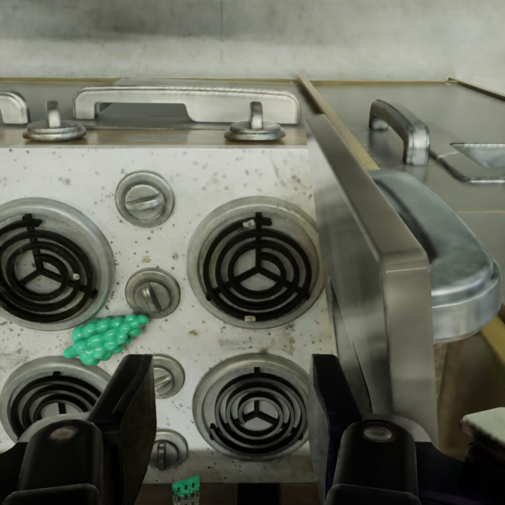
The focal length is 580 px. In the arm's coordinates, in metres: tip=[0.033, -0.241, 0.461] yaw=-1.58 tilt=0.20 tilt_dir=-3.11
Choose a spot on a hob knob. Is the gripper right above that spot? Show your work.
Hob knob: at (141, 197)
Spot straight below the gripper: (243, 95)
Gap right in the picture ~ -0.090 m
Gap up in the picture ~ -0.068 m
Picture right, in the arm's axes = (cos(yaw), sin(yaw)) = (cos(-1.58), sin(-1.58)) = (-0.009, -1.000)
Picture up, in the arm's axes = (-sin(yaw), cos(yaw)) = (1.000, -0.009)
Move = gap right * picture right + gap up * picture up = -0.090 * (-0.009, -1.000) + (-0.068) * (1.000, -0.009) = (-0.067, 0.091) m
Goal = tip + move = (0.033, -0.241) + (-0.067, 0.091) = (-0.034, -0.150) m
Distance to move = sqrt((-0.067)**2 + 0.091**2) = 0.113 m
Lined up (within 0.02 m)? 0.113 >= 0.02, so no
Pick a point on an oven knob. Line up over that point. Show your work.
Oven knob: at (256, 126)
Spot straight below the gripper: (243, 95)
Gap right in the picture ~ 0.012 m
Gap up in the picture ~ -0.013 m
Picture right, in the arm's axes = (cos(yaw), sin(yaw)) = (cos(-1.58), sin(-1.58)) = (-0.009, -1.000)
Picture up, in the arm's axes = (-sin(yaw), cos(yaw)) = (1.000, -0.009)
Move = gap right * picture right + gap up * picture up = 0.012 * (-0.009, -1.000) + (-0.013) * (1.000, -0.009) = (-0.013, -0.012) m
Goal = tip + move = (0.033, -0.241) + (-0.013, -0.012) = (0.020, -0.253) m
Distance to move = sqrt((-0.013)**2 + (-0.012)**2) = 0.018 m
Lined up to begin with (within 0.02 m)? 0.018 < 0.02, so yes
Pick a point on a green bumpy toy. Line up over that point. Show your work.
Green bumpy toy: at (95, 337)
Spot straight below the gripper: (243, 95)
Gap right in the picture ~ -0.139 m
Gap up in the picture ~ -0.197 m
Picture right, in the arm's axes = (cos(yaw), sin(yaw)) = (cos(-1.58), sin(-1.58)) = (-0.009, -1.000)
Picture up, in the arm's axes = (-sin(yaw), cos(yaw)) = (1.000, -0.009)
Move = gap right * picture right + gap up * picture up = -0.139 * (-0.009, -1.000) + (-0.197) * (1.000, -0.009) = (-0.196, 0.141) m
Goal = tip + move = (0.033, -0.241) + (-0.196, 0.141) = (-0.163, -0.100) m
Distance to move = sqrt((-0.196)**2 + 0.141**2) = 0.241 m
Lined up to begin with (within 0.02 m)? 0.241 >= 0.02, so no
